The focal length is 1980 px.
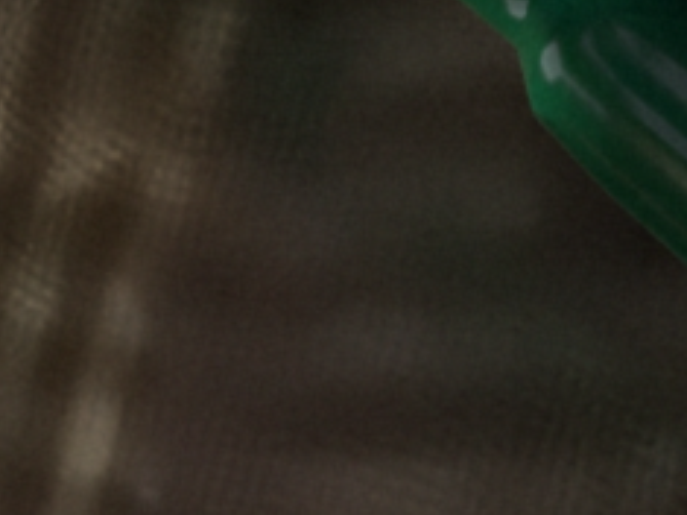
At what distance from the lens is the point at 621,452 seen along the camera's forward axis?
0.584 feet

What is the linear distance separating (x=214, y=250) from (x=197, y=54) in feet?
0.064

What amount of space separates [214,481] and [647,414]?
0.044m

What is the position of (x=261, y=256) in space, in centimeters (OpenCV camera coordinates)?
(-0.8, 0.0, 19.4)

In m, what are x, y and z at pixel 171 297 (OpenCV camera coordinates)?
(-0.017, 0.004, 0.199)

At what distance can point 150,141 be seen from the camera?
0.661 feet

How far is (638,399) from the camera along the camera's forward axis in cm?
17.8

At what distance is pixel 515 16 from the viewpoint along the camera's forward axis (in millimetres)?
173

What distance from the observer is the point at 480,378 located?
7.18 inches

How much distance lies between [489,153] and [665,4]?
0.028 metres

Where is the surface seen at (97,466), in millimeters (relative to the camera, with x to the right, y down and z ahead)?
(-24, 21, 203)

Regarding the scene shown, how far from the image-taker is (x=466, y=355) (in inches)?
7.21

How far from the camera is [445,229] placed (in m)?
0.186

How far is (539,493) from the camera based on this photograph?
180mm

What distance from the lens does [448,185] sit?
186 millimetres
